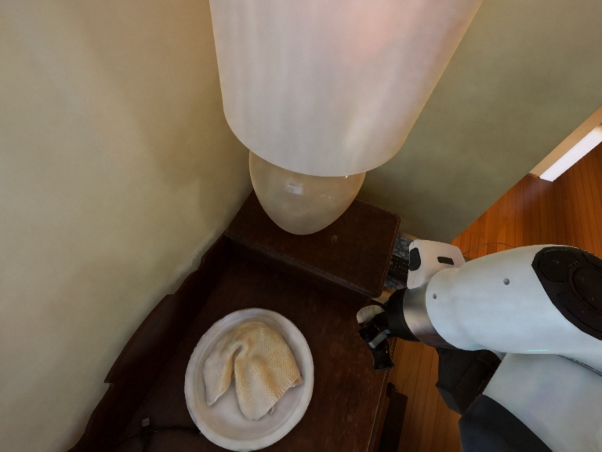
From the lens, the cream cloth at (266, 379) is about 54.7 centimetres away.
From the lens, the spot at (184, 282) is about 57.2 centimetres away.
From the lens, the spot at (592, 403) is about 20.0 centimetres away.
From the lens, the black cable at (146, 428) is about 53.6 centimetres away.
From the lens, the plate at (229, 430) is about 52.5 centimetres away.
From the lens, the spot at (428, 407) is about 133.1 centimetres away.
